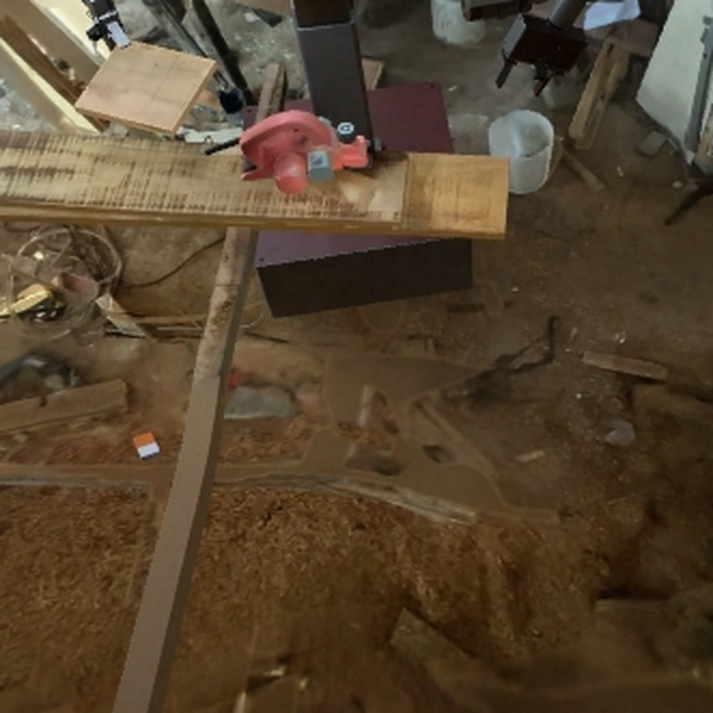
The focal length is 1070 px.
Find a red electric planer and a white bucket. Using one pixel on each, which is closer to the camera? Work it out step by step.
Red electric planer: at (296, 156), depth ≈ 218.9 cm
White bucket: at (524, 154), depth ≈ 339.3 cm
Comparison: 218.9 < 339.3
Closer to the camera: red electric planer
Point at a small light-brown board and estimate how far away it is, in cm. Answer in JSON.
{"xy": [126, 78], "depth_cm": 220.0}
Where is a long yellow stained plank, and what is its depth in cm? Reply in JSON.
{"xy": [7, 175], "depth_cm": 225.4}
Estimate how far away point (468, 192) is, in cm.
225.0
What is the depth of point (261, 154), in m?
2.20
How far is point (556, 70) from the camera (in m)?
2.21
